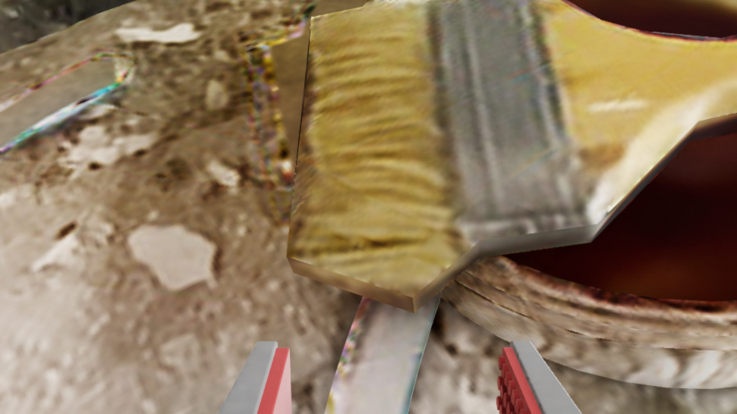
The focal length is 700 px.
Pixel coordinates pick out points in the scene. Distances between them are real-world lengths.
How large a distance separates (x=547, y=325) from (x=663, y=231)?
0.161 ft

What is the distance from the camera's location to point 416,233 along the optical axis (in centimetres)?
17.2

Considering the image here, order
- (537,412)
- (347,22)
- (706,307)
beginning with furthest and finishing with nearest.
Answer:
1. (347,22)
2. (706,307)
3. (537,412)

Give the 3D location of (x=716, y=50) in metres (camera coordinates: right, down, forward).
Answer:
(0.098, -0.044, 0.196)

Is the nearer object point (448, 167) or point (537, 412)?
point (537, 412)

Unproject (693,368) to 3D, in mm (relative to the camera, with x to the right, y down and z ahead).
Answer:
(86, 43, 185)

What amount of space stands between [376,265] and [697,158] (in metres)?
0.12

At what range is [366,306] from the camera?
20.2 centimetres

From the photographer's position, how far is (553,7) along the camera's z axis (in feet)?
0.70

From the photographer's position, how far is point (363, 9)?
22.6 cm

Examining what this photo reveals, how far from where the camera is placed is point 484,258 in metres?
0.18

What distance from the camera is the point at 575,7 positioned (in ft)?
0.71

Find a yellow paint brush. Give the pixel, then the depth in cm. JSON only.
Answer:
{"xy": [439, 90], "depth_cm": 19.9}

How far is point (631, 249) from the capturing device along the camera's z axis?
20.4cm

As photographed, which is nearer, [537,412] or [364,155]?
[537,412]

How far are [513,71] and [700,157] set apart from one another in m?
0.07

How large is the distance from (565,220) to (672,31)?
131 millimetres

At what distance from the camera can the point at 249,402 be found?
13.6 cm
